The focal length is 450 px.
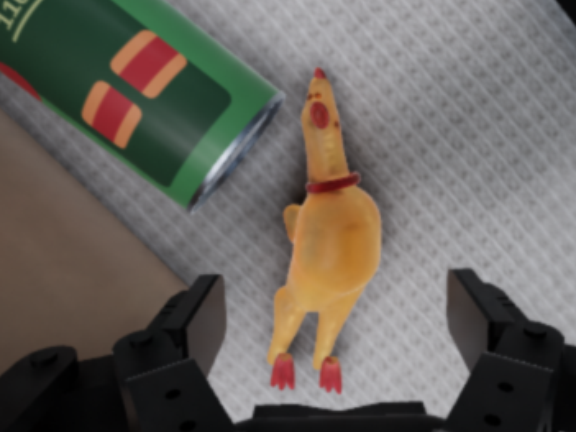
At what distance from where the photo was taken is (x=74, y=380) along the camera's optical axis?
10.5 cm

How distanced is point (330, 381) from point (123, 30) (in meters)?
0.185

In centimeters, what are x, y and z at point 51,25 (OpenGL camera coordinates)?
(-8.3, 6.8, -15.9)

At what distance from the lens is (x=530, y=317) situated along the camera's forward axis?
24.1 centimetres

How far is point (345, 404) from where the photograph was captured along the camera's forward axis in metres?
0.266

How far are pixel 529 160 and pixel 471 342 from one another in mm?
137

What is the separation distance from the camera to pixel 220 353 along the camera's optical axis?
0.868 ft

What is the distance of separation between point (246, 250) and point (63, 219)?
0.288ft

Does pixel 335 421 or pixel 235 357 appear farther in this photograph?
pixel 235 357

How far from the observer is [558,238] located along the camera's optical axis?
22.8 centimetres

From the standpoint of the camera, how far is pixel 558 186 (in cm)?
22.0

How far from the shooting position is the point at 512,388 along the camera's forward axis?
0.248 ft

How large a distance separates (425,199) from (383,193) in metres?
0.023

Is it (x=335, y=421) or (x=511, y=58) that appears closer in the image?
(x=335, y=421)

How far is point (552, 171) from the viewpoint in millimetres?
218

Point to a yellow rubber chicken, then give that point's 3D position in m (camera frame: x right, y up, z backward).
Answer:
(348, 214), at (0.029, 0.002, -0.202)

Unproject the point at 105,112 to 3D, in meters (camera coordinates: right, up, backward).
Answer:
(-0.066, 0.039, -0.168)

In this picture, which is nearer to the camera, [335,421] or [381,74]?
[335,421]
